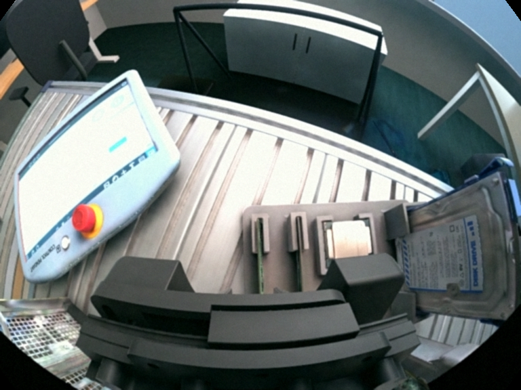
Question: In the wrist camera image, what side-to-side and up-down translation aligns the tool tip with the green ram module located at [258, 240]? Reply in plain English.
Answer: 0.6 centimetres to the right and 1.8 centimetres up, then it's aligned.

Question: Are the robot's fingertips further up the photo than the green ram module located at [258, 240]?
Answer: No.

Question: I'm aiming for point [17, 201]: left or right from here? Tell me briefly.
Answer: Point [17, 201]? left.

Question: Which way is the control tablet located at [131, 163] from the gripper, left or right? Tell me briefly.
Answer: left

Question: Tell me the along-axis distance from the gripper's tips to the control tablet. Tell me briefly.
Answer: 9.8 centimetres ahead.

